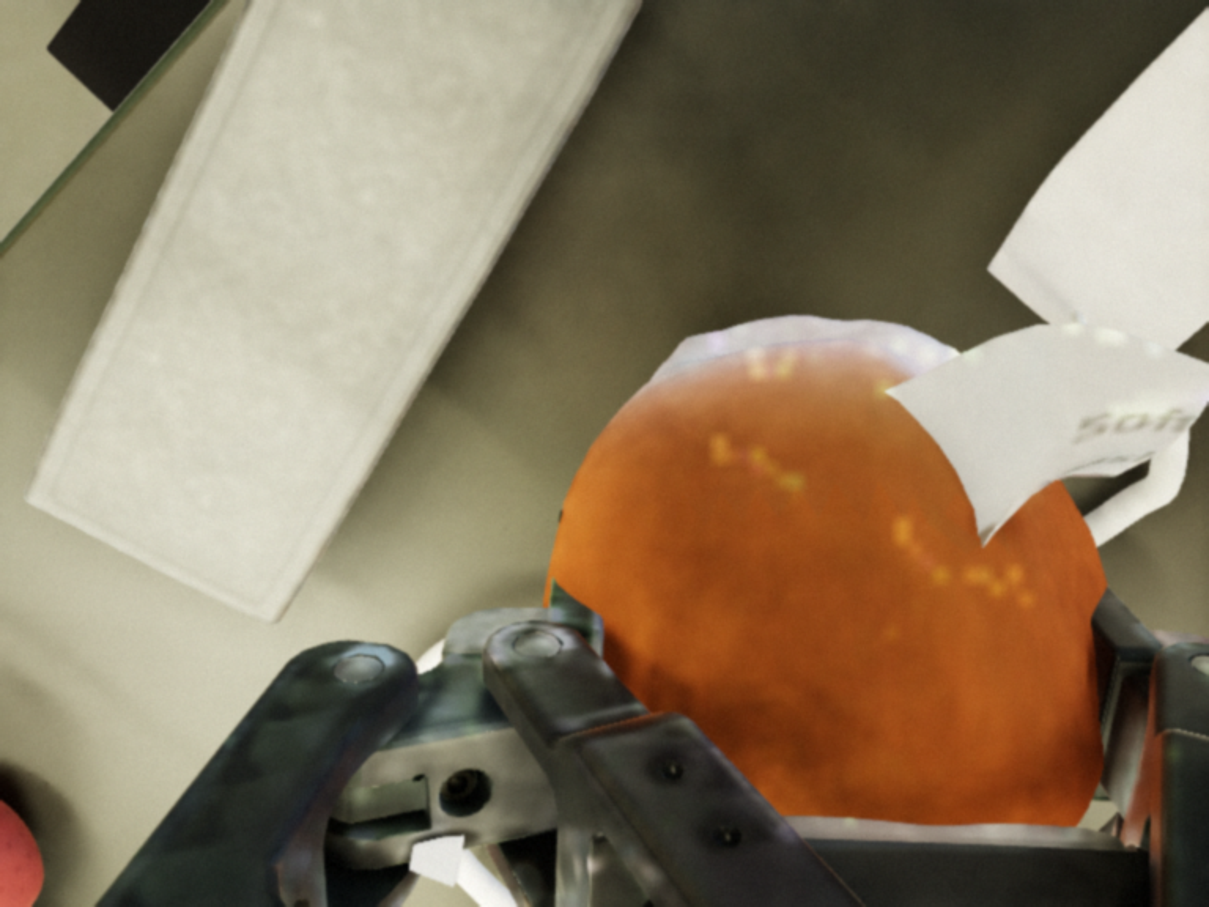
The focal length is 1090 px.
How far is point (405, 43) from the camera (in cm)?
16.3
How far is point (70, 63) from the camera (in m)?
0.769
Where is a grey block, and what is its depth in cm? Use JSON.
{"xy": [166, 447], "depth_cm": 18.6}
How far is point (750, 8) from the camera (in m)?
0.188
